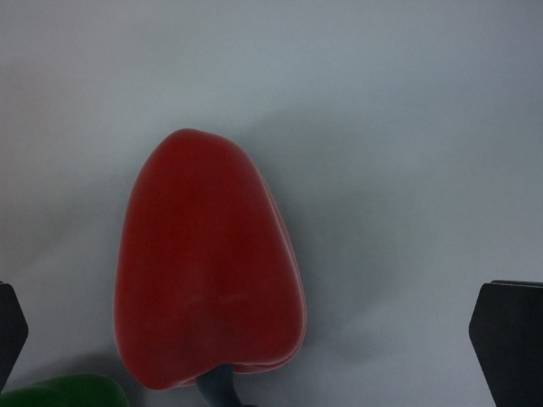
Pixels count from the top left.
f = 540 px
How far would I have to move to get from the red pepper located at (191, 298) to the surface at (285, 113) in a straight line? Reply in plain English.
It comes to 4 inches.

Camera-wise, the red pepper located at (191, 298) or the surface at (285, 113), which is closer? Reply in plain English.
Should be the red pepper located at (191, 298).

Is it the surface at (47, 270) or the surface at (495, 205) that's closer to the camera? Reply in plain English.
Going with the surface at (495, 205).

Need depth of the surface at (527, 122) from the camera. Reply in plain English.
Roughly 8 inches.

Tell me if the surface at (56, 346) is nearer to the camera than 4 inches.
No.

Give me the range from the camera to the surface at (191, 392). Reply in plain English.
The camera is 8 inches from the surface at (191, 392).

